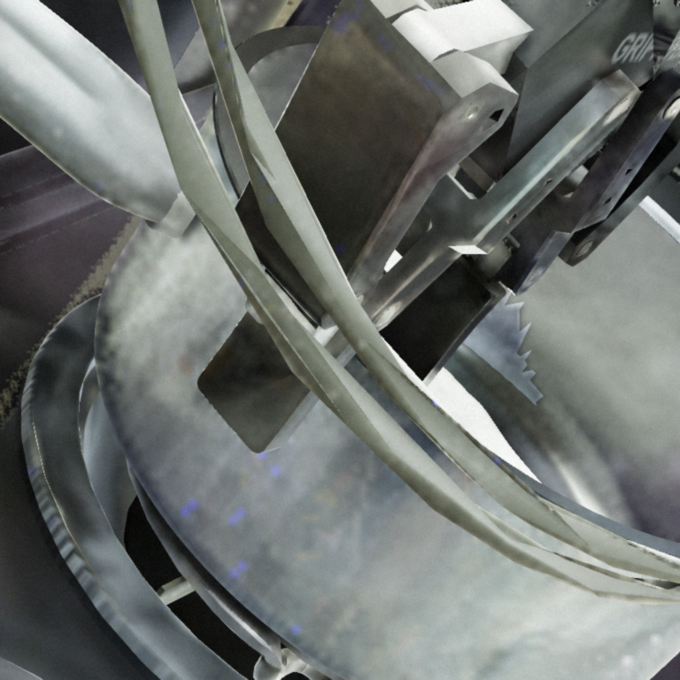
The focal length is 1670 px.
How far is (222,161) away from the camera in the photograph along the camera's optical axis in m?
0.394

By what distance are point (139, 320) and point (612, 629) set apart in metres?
0.135

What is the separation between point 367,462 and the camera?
366 millimetres

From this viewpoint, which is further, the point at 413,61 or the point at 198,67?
the point at 198,67

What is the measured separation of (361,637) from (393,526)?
32 millimetres

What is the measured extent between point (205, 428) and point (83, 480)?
45 millimetres

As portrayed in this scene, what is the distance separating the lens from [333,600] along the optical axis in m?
0.383

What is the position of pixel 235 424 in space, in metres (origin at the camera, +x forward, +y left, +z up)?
(0.338, 0.021, -0.017)

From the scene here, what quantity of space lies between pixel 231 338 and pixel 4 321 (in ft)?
0.446

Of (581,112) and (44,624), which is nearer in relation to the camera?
(581,112)

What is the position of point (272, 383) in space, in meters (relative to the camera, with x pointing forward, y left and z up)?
(0.331, 0.013, -0.009)

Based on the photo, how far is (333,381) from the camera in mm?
234

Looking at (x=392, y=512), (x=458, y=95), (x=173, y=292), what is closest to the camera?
(x=458, y=95)

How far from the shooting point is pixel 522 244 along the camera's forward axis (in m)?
0.357

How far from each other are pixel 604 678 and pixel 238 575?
9.4cm

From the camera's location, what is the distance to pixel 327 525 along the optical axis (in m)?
0.376

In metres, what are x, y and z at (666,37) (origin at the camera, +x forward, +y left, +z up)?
(0.304, -0.060, 0.055)

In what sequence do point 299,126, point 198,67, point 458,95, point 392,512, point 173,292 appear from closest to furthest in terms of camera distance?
point 458,95 < point 299,126 < point 392,512 < point 173,292 < point 198,67

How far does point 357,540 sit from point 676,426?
16.3cm

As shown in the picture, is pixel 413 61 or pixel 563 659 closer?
pixel 413 61

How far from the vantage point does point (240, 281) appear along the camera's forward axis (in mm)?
223

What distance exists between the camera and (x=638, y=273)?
514 millimetres

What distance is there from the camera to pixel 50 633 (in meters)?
0.379
